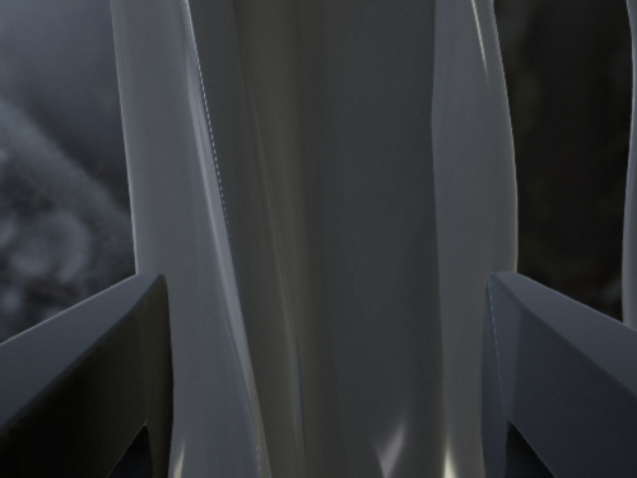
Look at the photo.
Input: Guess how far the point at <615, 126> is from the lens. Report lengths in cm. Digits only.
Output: 18.0
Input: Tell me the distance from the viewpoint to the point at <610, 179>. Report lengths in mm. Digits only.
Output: 181
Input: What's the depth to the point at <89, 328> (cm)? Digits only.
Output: 7.9
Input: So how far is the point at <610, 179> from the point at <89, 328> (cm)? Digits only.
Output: 11.9
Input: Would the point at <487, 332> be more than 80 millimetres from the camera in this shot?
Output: Yes
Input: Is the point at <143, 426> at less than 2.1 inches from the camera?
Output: No
